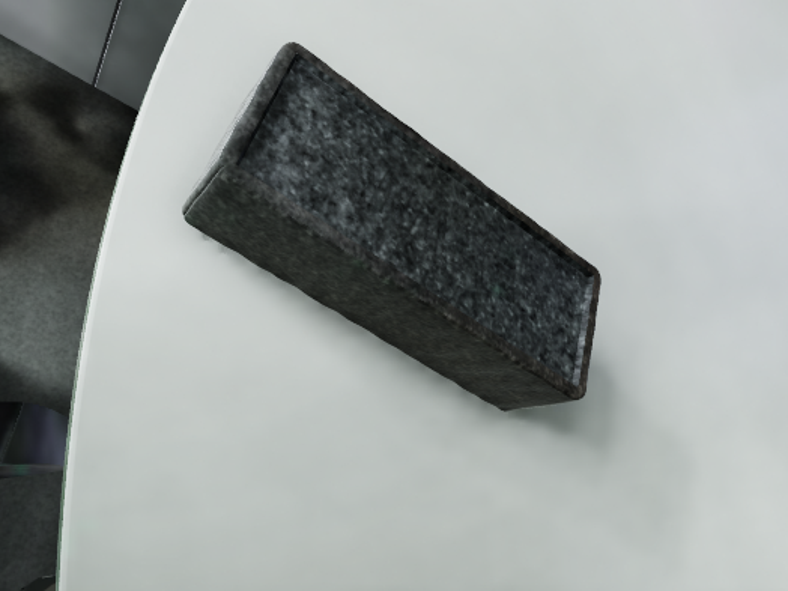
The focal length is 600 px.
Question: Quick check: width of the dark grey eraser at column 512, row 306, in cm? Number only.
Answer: 5.6

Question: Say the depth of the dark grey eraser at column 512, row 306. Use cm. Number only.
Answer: 17.6

